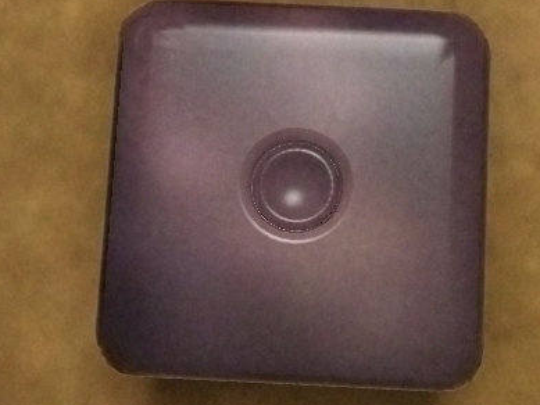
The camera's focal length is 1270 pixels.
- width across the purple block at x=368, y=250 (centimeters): 3.5
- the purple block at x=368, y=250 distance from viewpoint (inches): 4.5
